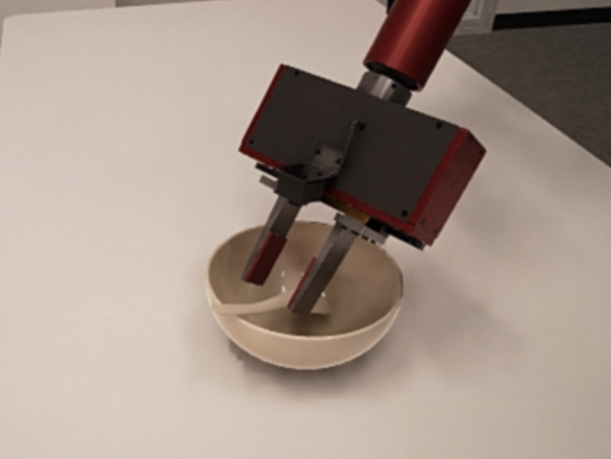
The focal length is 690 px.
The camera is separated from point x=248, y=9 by one hundred thirty-three centimetres.
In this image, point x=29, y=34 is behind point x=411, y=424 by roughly sixty-seven centimetres.
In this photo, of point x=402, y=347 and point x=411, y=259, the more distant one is point x=411, y=259.
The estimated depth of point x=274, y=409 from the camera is fifty centimetres.
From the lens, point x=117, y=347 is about fifty-four centimetres away.
